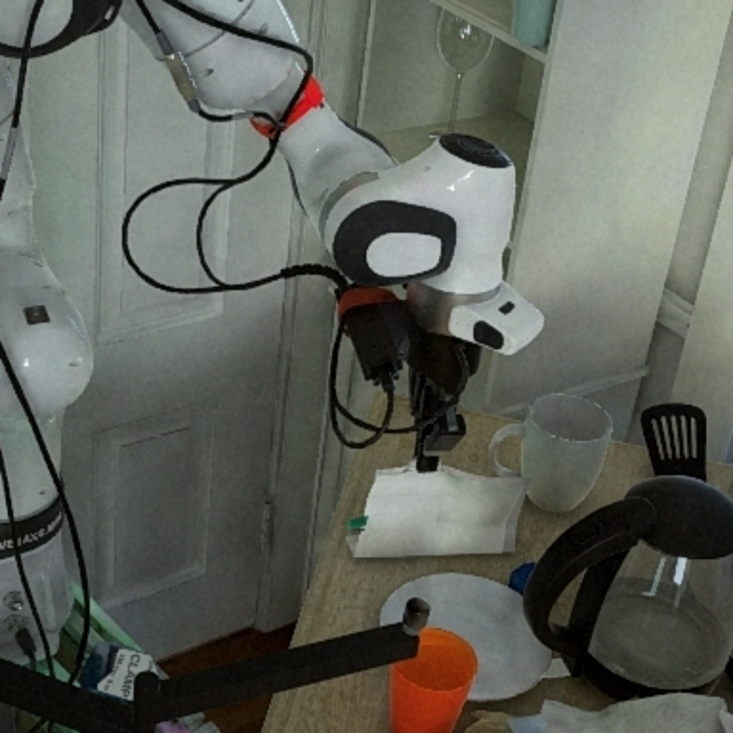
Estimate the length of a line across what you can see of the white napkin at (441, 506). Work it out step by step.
Actual size ≈ 16.8 cm
Endpoints: (366, 506), (521, 506)
Size in pixels = 521 - 366 = 155 px
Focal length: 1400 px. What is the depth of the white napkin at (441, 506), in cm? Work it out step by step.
Distance from the camera = focal length · actual size / size in pixels = 1400 · 16.8 / 155 = 151.7 cm
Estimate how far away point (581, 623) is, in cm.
132.6
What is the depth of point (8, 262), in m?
1.191
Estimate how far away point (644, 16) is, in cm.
167.8
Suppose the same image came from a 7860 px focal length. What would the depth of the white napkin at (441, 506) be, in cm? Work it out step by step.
Distance from the camera = focal length · actual size / size in pixels = 7860 · 16.8 / 155 = 851.9 cm
